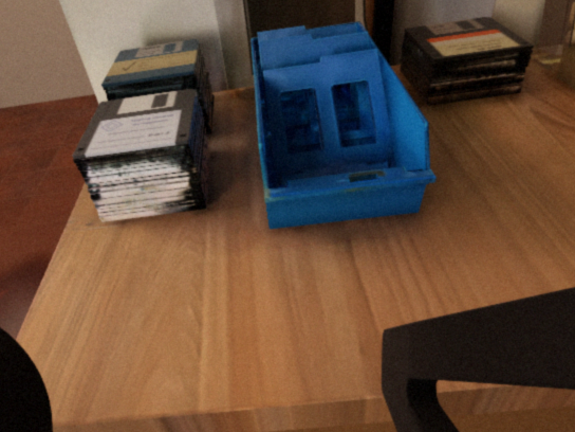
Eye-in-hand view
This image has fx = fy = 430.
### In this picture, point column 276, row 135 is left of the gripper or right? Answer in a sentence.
Aligning the TCP with point column 276, row 135 requires a shift to the right.

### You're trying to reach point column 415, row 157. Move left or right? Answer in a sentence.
The side of the gripper that point column 415, row 157 is on is the right.

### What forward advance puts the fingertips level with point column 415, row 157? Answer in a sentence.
The approach-axis offset between the TCP and point column 415, row 157 is 214mm.

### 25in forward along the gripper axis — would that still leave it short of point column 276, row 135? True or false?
False.

